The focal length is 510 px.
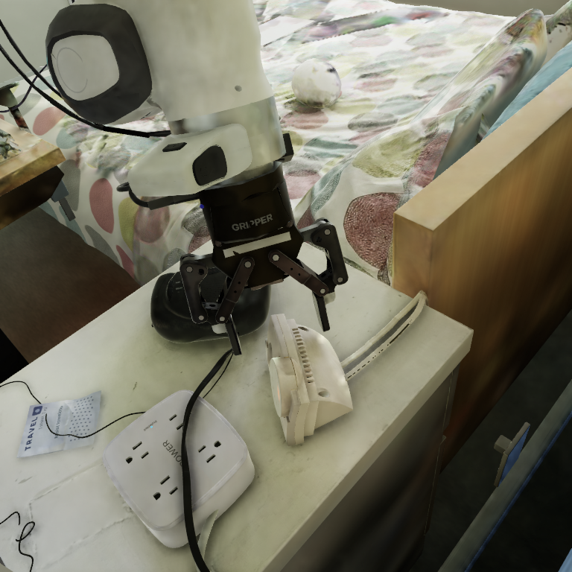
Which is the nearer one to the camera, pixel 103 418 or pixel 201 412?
pixel 201 412

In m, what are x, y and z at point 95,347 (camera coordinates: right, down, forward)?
(-0.220, 0.071, 0.590)

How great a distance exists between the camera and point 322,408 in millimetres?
451

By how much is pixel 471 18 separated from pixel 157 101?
73.76 inches

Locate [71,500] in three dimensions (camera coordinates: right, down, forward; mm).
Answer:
(-194, 193, 461)

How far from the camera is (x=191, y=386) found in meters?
0.533

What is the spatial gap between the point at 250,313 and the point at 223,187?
0.181m

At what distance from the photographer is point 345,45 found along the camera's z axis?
73.39 inches

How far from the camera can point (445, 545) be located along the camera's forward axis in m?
1.011

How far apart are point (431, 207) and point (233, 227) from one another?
0.250m

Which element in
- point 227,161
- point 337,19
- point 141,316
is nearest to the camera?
point 227,161

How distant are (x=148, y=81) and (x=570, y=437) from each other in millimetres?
1158

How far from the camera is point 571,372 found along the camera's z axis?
1245mm

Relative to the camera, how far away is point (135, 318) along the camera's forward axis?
61.5 centimetres

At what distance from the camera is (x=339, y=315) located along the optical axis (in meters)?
0.578

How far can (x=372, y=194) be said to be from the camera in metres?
0.779
